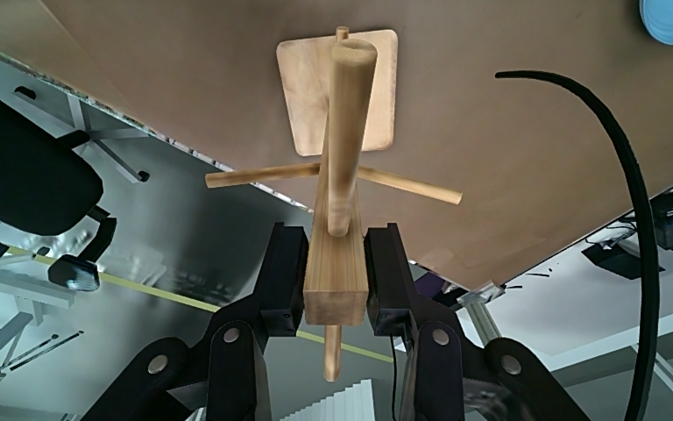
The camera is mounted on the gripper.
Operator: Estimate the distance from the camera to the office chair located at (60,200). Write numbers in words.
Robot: Thirty-three inches
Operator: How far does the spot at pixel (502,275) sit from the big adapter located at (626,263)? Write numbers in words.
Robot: Ten inches
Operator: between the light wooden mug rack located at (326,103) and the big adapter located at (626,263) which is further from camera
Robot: The big adapter
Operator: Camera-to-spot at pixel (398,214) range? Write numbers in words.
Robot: Twenty-one inches
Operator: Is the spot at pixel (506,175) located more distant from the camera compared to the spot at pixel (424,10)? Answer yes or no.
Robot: Yes
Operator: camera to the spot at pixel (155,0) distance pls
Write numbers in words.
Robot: Twelve inches
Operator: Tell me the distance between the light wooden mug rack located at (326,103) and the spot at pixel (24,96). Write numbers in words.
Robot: Fifty-nine inches
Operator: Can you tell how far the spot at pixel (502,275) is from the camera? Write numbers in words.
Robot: Twenty-six inches
